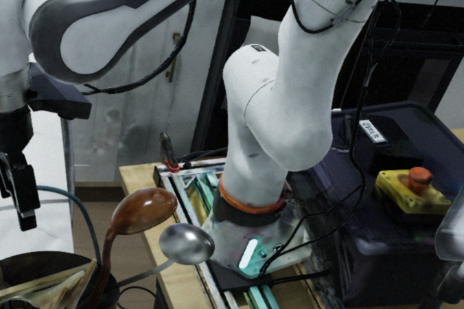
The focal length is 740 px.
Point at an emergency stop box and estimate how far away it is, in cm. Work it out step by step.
Position in the image: (396, 191)
Opposite edges: (391, 216), (432, 175)
Size in pixels = √((432 − 391)² + (216 − 175)²) = 58 px
Actual size ≈ 10.1 cm
Distance = focal length × actual size ÷ size in pixels = 740 × 10.1 ÷ 58 = 128.9 cm
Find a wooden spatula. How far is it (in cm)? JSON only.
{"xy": [48, 280], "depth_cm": 92.0}
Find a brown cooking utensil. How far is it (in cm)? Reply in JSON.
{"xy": [160, 202], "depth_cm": 96.0}
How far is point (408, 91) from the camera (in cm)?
233.5
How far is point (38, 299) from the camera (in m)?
0.853
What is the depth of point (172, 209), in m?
0.967
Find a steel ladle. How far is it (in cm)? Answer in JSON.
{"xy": [179, 240], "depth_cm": 87.0}
